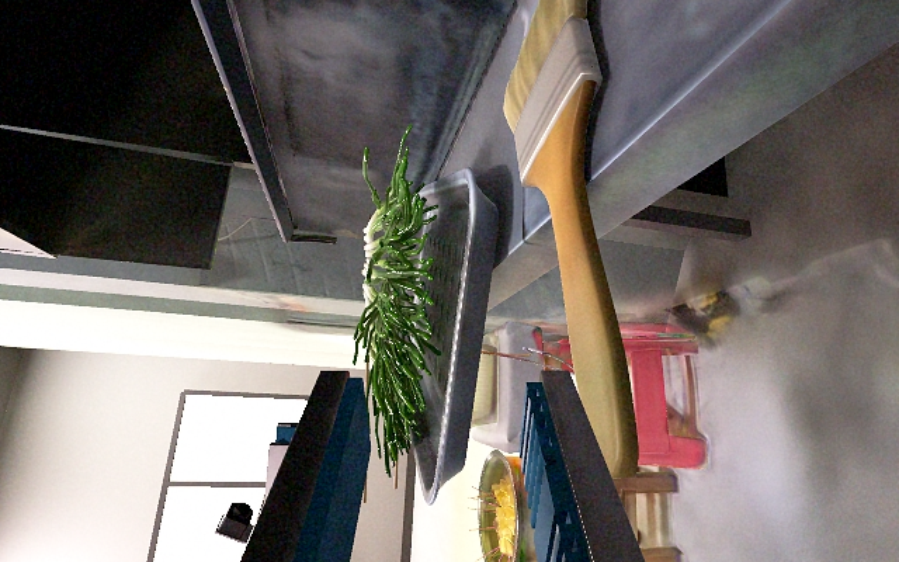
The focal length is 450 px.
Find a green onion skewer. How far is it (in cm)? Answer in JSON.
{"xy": [377, 364], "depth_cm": 34.9}
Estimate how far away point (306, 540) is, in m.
0.06
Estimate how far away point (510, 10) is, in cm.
27.6
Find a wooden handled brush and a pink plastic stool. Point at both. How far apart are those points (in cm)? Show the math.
Wooden handled brush: pixel (568, 85), depth ≈ 15.7 cm
Pink plastic stool: pixel (649, 441), depth ≈ 100.8 cm
Gap across the image ≈ 59.3 cm
Depth gap = 100.8 − 15.7 = 85.1 cm
Distance = √(gap across the image² + depth gap²) = √(59.3² + 85.1²) = 103.7 cm
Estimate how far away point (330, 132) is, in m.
0.41
